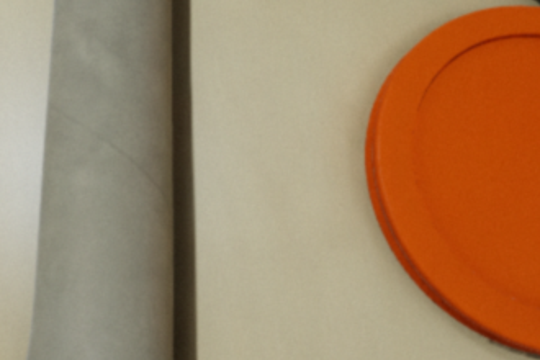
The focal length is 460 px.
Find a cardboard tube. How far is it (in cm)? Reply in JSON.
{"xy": [81, 277], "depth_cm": 13.8}
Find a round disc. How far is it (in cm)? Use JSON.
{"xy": [513, 189], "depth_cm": 19.3}
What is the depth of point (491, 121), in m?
0.199
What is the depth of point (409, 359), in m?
0.183
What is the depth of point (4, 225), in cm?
18.5
